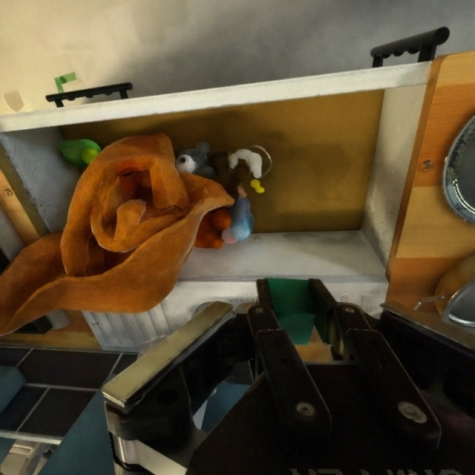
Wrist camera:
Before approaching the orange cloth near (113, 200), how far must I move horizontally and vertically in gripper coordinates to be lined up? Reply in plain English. Aligning the claw with the orange cloth near (113, 200) in the end effector's frame takes 13.7 centimeters to the left and 5.1 centimeters up.
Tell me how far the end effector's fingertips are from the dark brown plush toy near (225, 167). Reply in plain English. The dark brown plush toy near (225, 167) is located 14.1 centimeters from the end effector's fingertips.
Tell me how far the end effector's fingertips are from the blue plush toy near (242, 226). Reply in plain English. The blue plush toy near (242, 226) is located 12.6 centimeters from the end effector's fingertips.
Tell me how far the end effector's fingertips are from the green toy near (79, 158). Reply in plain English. The green toy near (79, 158) is located 24.2 centimeters from the end effector's fingertips.
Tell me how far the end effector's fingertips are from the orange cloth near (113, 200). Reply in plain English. The orange cloth near (113, 200) is located 16.1 centimeters from the end effector's fingertips.
